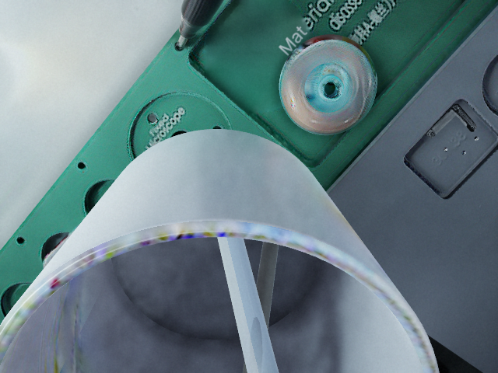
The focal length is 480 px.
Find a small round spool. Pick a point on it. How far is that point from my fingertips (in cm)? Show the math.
Where the fingertips would meet: pixel (216, 346), depth ≈ 11.0 cm
Small round spool: pixel (320, 65), depth ≈ 20.4 cm
Forward = object depth - fingertip depth = 20.4 - 11.0 = 9.4 cm
Right of the fingertips ≈ 3.8 cm
Down from the fingertips ≈ -8.9 cm
Straight-line distance = √(forward² + right² + down²) = √(9.4² + 3.8² + (-8.9)²) = 13.5 cm
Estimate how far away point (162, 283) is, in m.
0.166
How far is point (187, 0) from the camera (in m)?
0.160
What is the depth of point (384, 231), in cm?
22.6
